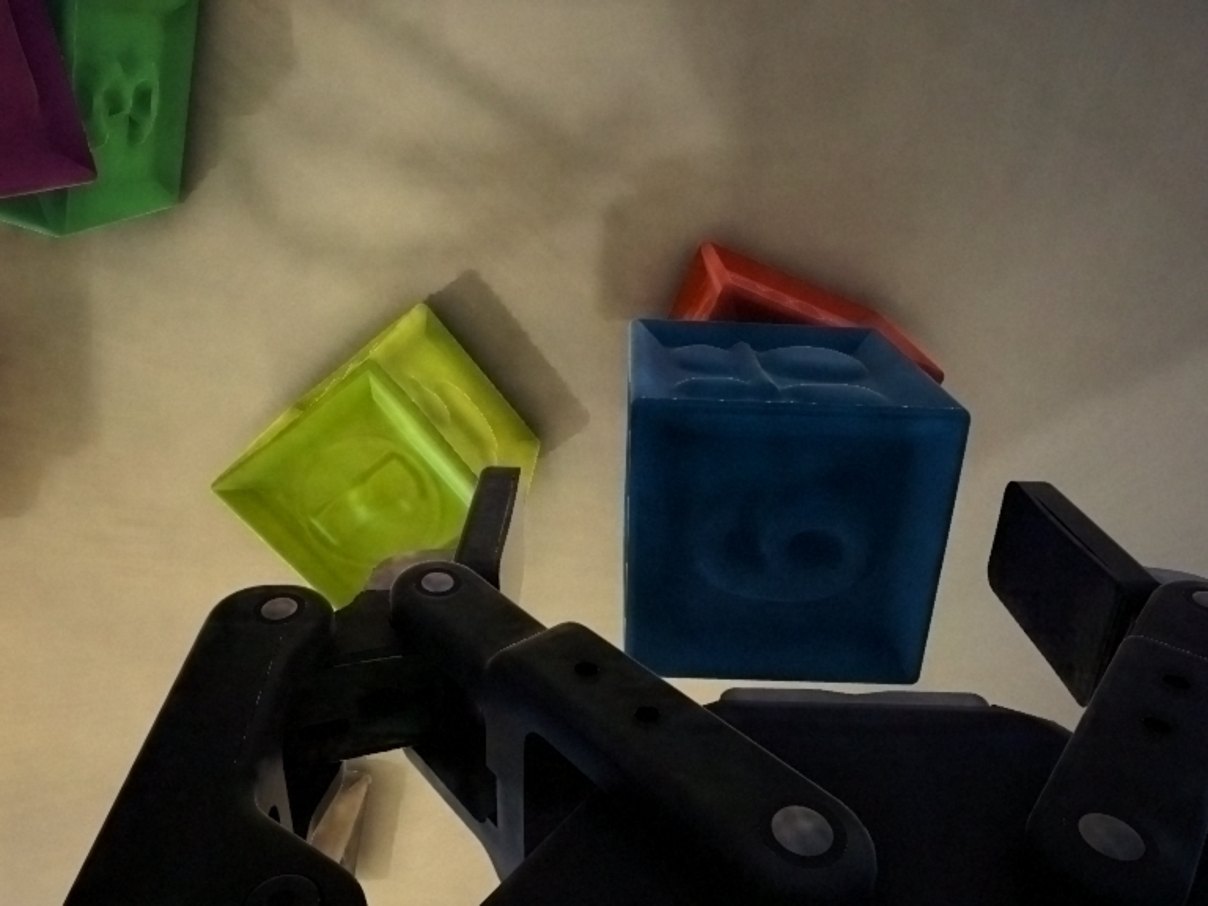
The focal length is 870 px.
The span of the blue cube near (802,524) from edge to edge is 5.5 cm.
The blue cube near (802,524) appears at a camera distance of 14.9 cm.
